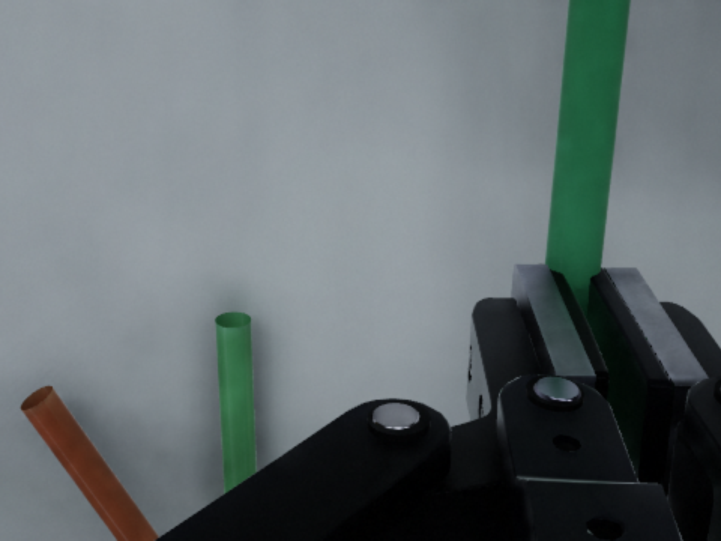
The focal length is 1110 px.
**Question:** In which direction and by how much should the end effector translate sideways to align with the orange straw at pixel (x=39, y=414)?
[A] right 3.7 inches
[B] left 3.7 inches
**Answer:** B

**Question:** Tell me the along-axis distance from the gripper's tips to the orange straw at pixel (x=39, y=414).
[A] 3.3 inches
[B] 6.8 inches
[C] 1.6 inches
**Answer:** C

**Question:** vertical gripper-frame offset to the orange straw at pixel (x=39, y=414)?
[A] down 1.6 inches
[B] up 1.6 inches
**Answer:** A

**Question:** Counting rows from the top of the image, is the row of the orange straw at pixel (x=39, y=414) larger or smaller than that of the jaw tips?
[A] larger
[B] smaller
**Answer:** A

